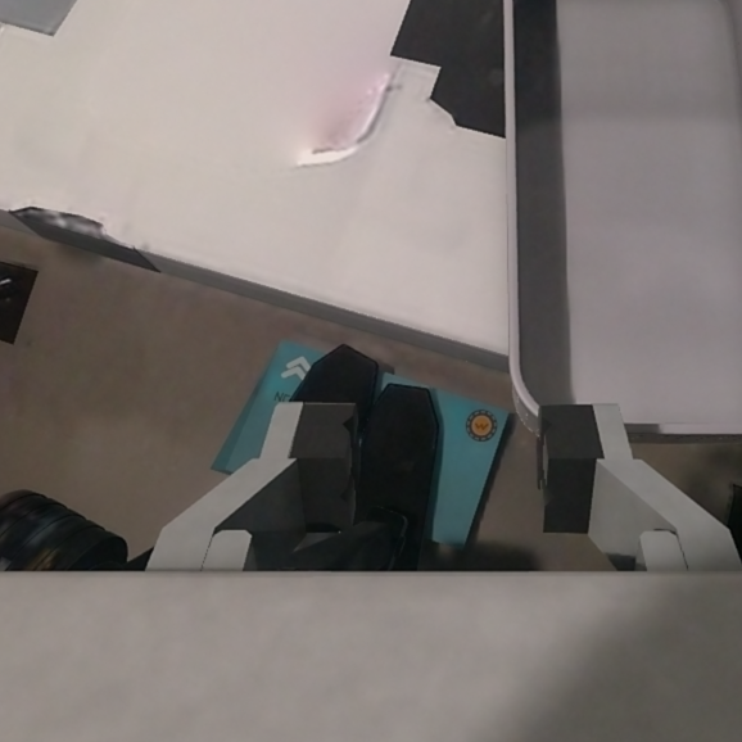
How far forward must the end effector still travel before its fingertips draw even with the grey container seen at (615,257)? Round it. Don't use digits. Four inches
Should the end effector go left or right so it's aligned with the grey container seen at (615,257)? Right
how far to the surface at (17,216) from the fingertips
Round it. Don't use digits. Eight inches
